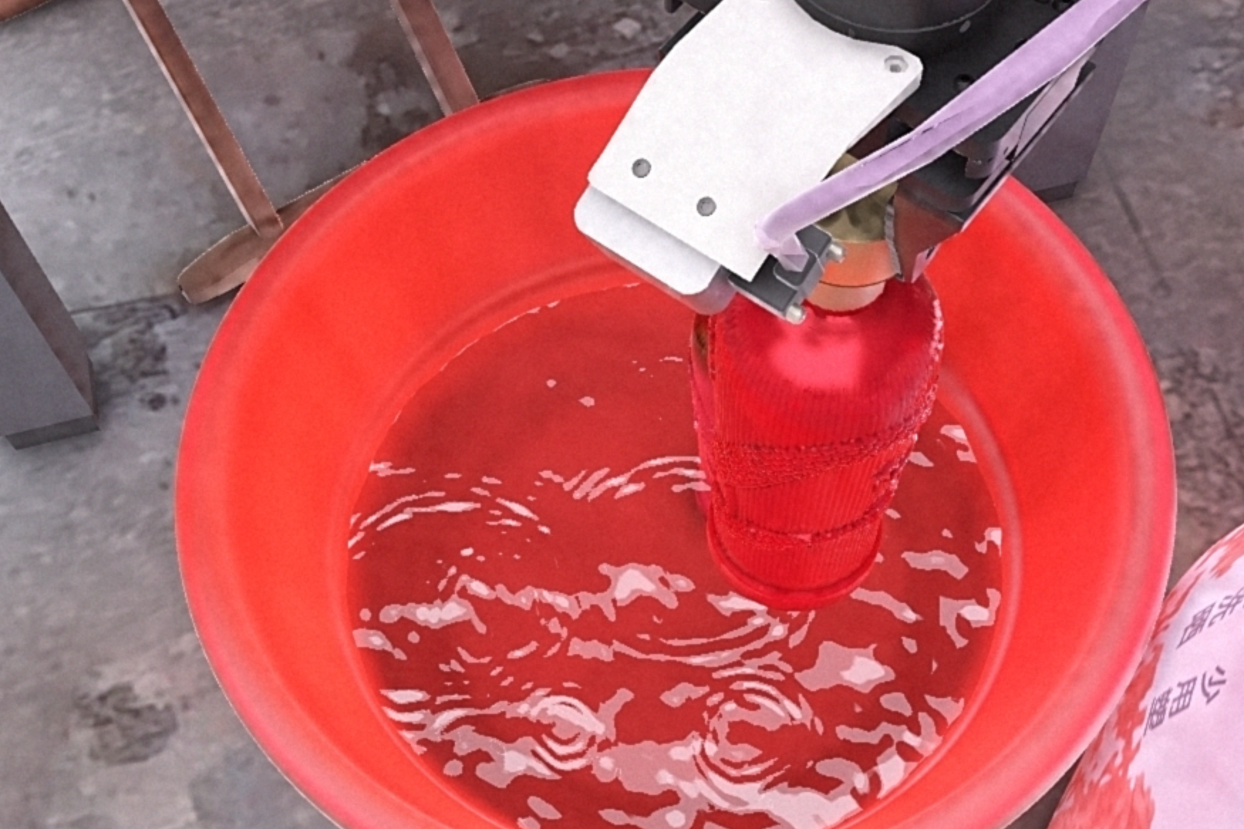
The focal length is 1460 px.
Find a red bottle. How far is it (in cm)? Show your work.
Location: (778, 438)
Endpoints: (712, 439), (915, 441)
Span in the image = √((915 − 712)² + (441 − 439)²) = 203 px
Actual span ≈ 7.7 cm
Depth = focal length × actual span / span in the image = 1460 × 7.7 / 203 = 55.4 cm
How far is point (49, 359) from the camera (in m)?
0.798
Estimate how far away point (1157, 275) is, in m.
0.901
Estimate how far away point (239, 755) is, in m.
0.767
